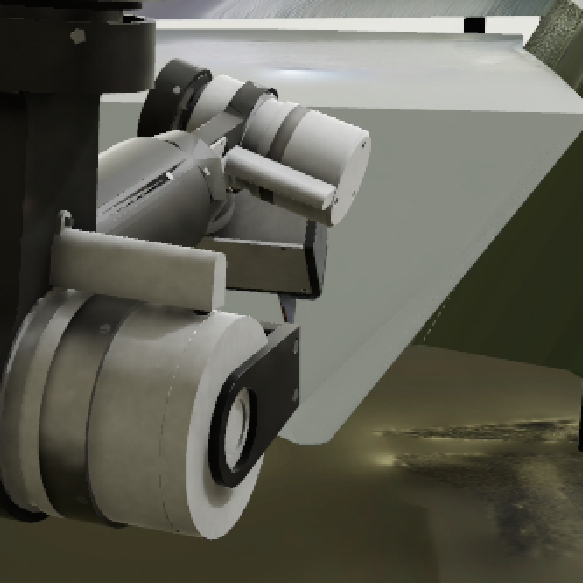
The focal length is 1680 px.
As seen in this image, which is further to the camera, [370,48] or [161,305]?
[370,48]

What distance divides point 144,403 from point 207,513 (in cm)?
4.7

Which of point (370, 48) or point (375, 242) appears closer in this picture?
point (375, 242)

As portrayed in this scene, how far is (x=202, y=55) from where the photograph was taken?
1362 millimetres

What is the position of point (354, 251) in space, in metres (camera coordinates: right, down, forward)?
(0.046, -0.030, 1.233)

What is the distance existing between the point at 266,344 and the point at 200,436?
0.059 meters

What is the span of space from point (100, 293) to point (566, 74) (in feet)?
2.612

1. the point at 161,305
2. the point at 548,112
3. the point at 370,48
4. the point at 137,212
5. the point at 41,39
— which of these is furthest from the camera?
the point at 370,48

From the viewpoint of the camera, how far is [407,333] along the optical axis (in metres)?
1.218

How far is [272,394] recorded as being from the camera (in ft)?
1.974

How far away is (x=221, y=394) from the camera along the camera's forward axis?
562 millimetres

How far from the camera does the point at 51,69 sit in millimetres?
541

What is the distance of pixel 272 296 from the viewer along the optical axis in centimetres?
124.2

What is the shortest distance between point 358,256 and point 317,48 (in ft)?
0.784

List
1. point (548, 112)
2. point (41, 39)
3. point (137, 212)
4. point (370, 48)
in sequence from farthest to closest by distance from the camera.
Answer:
point (370, 48)
point (548, 112)
point (137, 212)
point (41, 39)

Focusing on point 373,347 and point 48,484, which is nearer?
point 48,484

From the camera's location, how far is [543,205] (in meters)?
1.282

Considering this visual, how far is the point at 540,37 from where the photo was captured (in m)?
1.383

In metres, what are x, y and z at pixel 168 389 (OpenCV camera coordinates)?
(-0.040, 0.032, 0.547)

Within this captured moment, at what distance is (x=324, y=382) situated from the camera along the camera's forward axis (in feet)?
4.094

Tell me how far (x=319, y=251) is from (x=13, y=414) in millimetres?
515

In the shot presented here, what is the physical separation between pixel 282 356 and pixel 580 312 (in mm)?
723

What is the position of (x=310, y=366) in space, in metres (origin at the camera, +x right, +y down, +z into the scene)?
(0.014, 0.056, 1.248)
